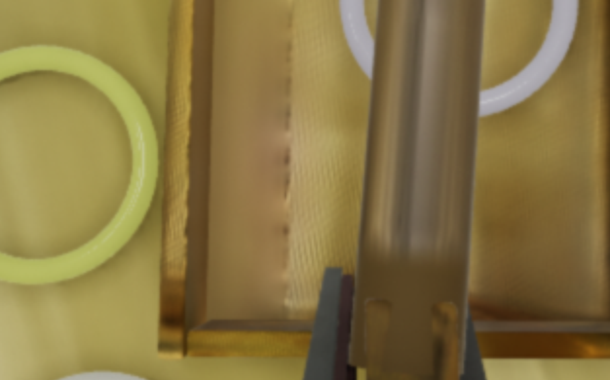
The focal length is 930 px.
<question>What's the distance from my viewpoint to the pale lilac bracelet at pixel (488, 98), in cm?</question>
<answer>approx. 27.1 centimeters</answer>
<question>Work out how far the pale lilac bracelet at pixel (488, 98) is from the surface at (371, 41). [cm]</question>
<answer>approx. 3.9 centimeters</answer>
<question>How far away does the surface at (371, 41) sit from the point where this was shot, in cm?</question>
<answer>approx. 27.6 centimeters</answer>
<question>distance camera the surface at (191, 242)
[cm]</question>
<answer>approx. 26.0 centimeters</answer>
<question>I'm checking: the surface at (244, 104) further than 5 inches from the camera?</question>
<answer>yep</answer>
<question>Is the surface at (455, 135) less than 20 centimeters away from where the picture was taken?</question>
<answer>yep</answer>
